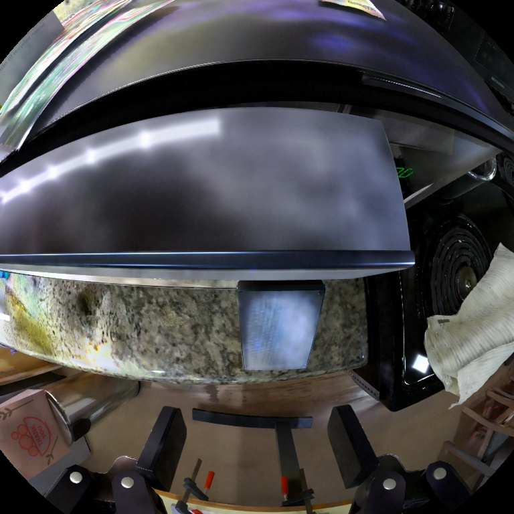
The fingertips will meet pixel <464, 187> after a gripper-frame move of 294 mm to the right, 151 mm up and 143 mm forward.
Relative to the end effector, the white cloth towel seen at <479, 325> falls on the right.
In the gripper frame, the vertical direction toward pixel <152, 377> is down.
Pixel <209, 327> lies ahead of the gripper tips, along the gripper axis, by 214 mm.
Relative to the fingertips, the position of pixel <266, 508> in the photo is lower.
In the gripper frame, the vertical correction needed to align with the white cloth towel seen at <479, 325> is 46 mm down.
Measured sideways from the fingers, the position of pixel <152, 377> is 171 mm to the left.
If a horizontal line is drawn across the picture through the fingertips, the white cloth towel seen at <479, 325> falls above it.
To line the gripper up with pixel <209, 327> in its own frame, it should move 71 mm to the left and 66 mm down.
